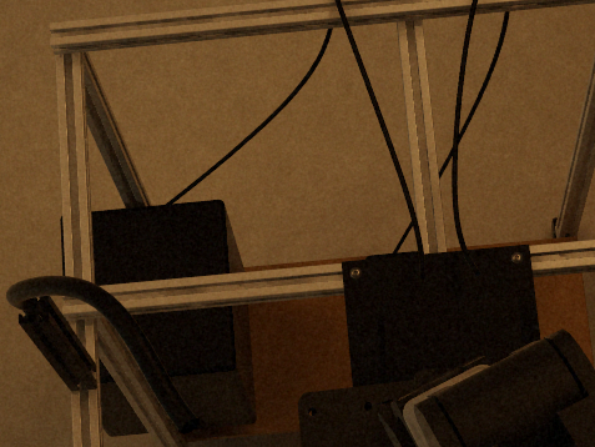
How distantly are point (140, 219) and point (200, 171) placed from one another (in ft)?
1.269

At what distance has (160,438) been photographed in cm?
203.7

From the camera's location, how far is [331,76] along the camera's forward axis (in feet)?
7.744

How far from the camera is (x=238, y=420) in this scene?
212.8 centimetres

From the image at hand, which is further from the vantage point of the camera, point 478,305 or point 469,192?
point 469,192

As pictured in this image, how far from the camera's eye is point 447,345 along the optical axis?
4.831ft

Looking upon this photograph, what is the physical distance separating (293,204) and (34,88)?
339 millimetres

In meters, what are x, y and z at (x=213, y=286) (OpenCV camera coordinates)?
(-0.062, 0.047, 1.517)

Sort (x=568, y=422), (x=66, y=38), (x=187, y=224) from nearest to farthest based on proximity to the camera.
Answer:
(x=568, y=422), (x=66, y=38), (x=187, y=224)

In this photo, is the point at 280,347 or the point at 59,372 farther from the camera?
the point at 280,347

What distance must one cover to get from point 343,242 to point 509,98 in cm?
25.8

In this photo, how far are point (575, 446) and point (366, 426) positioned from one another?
16.63 inches

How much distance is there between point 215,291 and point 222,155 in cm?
83.4

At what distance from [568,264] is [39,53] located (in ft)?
3.440

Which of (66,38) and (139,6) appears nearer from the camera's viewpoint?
(66,38)

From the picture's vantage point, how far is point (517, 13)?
237.0cm

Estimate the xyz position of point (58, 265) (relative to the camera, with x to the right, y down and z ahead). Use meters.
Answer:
(-0.273, 0.048, 2.313)

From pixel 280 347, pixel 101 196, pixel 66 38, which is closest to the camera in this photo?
pixel 66 38

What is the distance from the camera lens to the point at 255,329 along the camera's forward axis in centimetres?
218.7

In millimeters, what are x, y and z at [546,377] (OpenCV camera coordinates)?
(129, 80, 1050)

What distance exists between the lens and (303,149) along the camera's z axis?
7.665 ft

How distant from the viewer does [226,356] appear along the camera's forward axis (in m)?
1.911

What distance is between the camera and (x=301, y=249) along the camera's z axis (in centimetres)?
230.2
